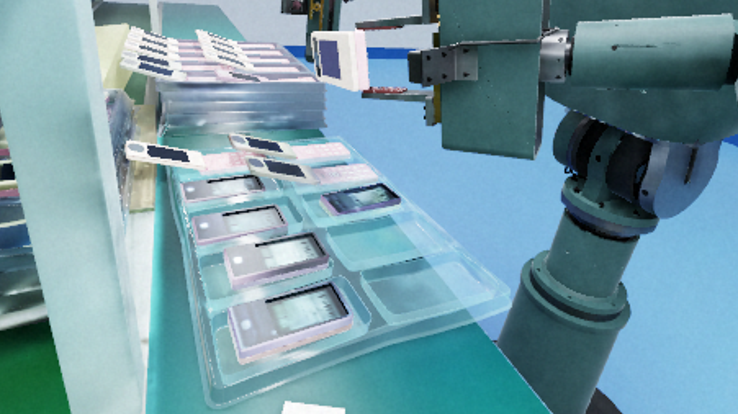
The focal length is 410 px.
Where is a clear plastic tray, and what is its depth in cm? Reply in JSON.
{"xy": [398, 297], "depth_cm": 43.7}
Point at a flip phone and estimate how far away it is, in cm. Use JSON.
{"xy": [334, 67], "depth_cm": 41.2}
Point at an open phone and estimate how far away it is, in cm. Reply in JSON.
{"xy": [267, 164], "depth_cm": 59.8}
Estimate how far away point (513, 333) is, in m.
0.686
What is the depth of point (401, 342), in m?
0.385
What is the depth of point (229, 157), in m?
0.666
